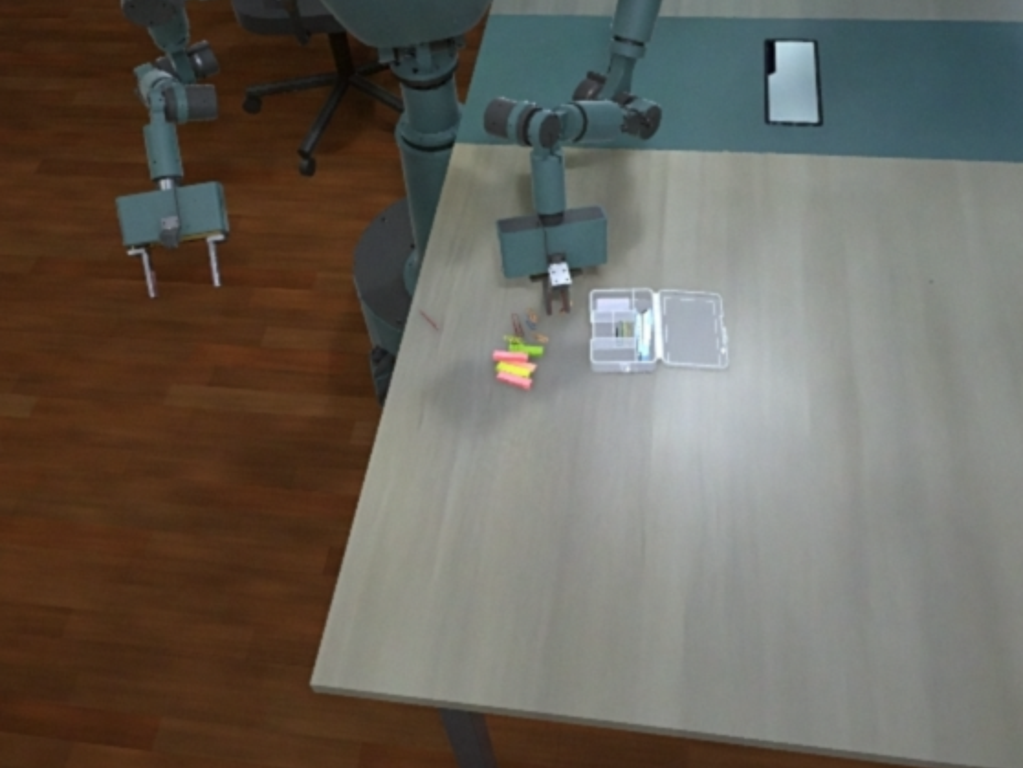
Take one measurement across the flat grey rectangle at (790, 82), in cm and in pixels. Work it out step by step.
Actual size ≈ 8.5 cm
Endpoints: (768, 82), (815, 82)
Size in pixels = 815 - 768 = 47 px
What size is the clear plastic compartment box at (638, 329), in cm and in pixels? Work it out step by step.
Actual size ≈ 19.8 cm
Endpoints: (592, 329), (725, 329)
Size in pixels = 725 - 592 = 133 px
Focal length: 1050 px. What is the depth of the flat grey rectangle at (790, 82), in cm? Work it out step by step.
Depth = focal length × actual size / size in pixels = 1050 × 8.5 / 47 = 189.9 cm
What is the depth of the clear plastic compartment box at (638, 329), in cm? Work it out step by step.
Depth = focal length × actual size / size in pixels = 1050 × 19.8 / 133 = 156.3 cm
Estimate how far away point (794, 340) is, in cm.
155.4
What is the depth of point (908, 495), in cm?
137.6
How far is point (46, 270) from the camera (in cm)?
284.5
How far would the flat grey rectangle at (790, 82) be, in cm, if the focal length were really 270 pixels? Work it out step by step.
Depth = focal length × actual size / size in pixels = 270 × 8.5 / 47 = 48.8 cm
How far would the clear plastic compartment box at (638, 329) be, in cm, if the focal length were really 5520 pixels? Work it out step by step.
Depth = focal length × actual size / size in pixels = 5520 × 19.8 / 133 = 821.8 cm
